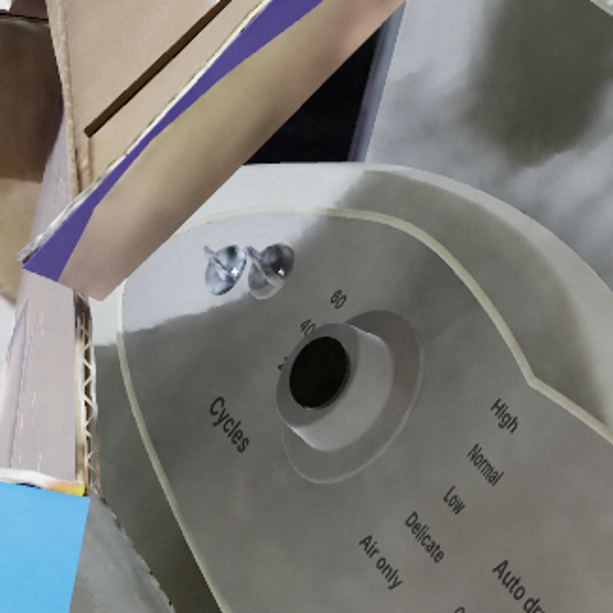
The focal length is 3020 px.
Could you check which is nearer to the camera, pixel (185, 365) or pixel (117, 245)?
pixel (117, 245)
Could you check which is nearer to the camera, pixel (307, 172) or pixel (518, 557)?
pixel (518, 557)
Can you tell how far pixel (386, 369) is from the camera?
41.8 inches
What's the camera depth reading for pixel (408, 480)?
40.8 inches
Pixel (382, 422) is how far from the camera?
41.6 inches
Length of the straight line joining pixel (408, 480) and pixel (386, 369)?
1.8 inches
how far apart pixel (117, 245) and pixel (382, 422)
17.2 inches
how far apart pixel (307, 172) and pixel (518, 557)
9.4 inches
